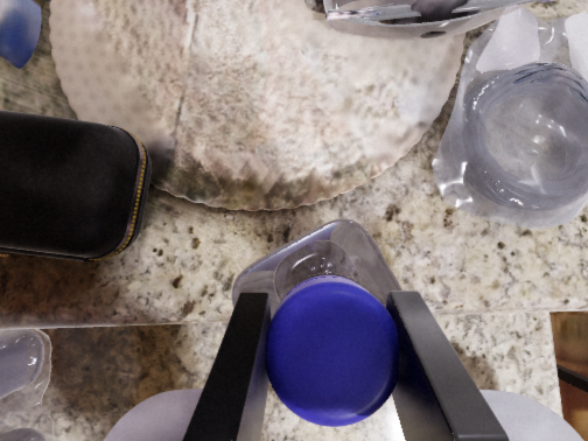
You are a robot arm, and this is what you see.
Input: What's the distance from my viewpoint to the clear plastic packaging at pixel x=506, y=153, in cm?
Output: Roughly 22.7 cm from the viewpoint.
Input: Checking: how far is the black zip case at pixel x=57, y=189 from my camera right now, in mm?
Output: It's about 201 mm away.
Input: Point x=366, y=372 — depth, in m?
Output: Close to 0.060 m.
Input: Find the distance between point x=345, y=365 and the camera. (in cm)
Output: Its depth is about 6.1 cm.
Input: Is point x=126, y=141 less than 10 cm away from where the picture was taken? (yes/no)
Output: No.
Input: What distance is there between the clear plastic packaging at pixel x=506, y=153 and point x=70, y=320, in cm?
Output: Around 38.3 cm, point to point.
